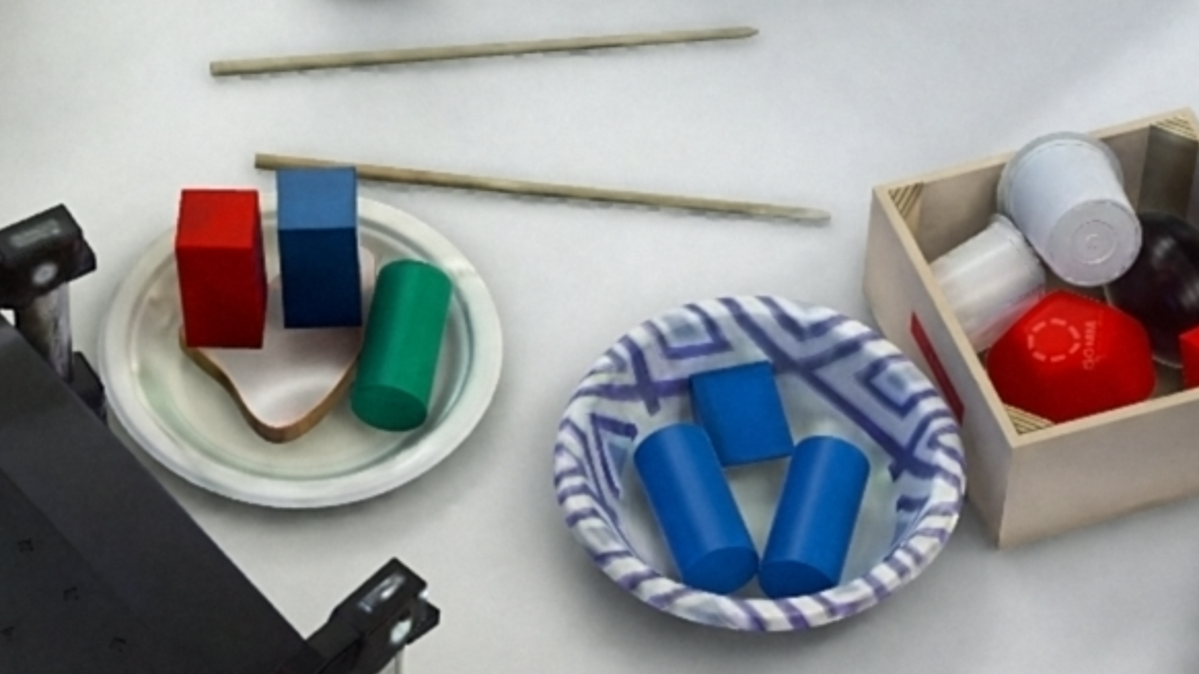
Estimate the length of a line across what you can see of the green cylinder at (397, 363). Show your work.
Physical size ≈ 6.6 cm
Edges: (383, 431), (420, 261)
Size in the image = √((420 − 383)² + (431 − 261)²) = 174 px
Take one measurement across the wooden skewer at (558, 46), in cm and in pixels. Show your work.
Physical size ≈ 22.0 cm
Edges: (210, 69), (756, 33)
Size in the image = √((756 − 210)² + (69 − 33)²) = 547 px
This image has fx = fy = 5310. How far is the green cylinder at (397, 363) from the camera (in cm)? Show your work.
Distance from the camera = focal length × physical size ÷ size in the image = 5310 × 6.6 ÷ 174 = 201.4 cm
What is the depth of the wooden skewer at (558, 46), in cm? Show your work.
Distance from the camera = focal length × physical size ÷ size in the image = 5310 × 22.0 ÷ 547 = 213.6 cm
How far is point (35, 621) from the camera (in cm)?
174.5
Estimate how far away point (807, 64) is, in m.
2.127
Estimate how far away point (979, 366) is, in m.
1.938
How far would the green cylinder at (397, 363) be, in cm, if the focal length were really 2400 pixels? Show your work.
Distance from the camera = focal length × physical size ÷ size in the image = 2400 × 6.6 ÷ 174 = 91.0 cm
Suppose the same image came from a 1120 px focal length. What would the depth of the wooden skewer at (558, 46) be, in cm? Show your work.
Distance from the camera = focal length × physical size ÷ size in the image = 1120 × 22.0 ÷ 547 = 45.0 cm
